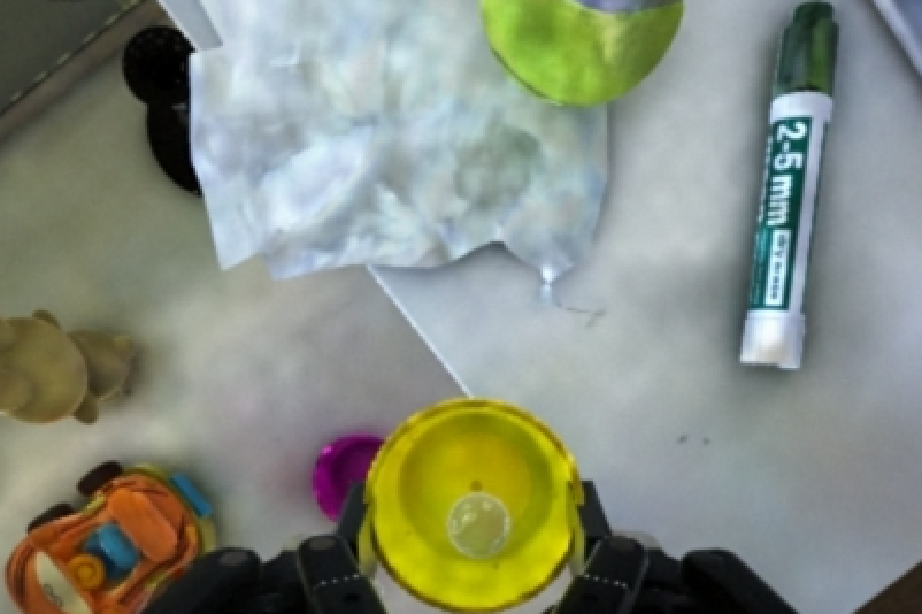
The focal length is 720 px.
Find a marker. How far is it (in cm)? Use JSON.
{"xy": [789, 164], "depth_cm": 24.4}
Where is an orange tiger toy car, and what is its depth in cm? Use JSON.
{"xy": [109, 587], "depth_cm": 44.6}
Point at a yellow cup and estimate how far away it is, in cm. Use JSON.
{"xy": [440, 438], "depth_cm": 22.3}
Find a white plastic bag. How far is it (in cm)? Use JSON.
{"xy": [320, 155], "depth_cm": 25.0}
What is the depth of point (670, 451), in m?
0.267
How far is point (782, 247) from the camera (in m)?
0.245
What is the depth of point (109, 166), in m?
0.466
